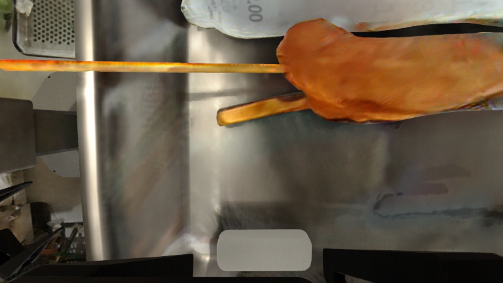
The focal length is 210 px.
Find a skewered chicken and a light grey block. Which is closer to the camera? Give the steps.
Skewered chicken: at (394, 76), depth ≈ 10.4 cm
Light grey block: at (248, 248), depth ≈ 12.4 cm
Comparison: 10.4 < 12.4
Answer: skewered chicken
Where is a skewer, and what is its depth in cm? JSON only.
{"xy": [167, 67], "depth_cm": 8.6}
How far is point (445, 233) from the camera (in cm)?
13.5
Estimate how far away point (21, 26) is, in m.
0.44
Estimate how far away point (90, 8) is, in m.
0.08
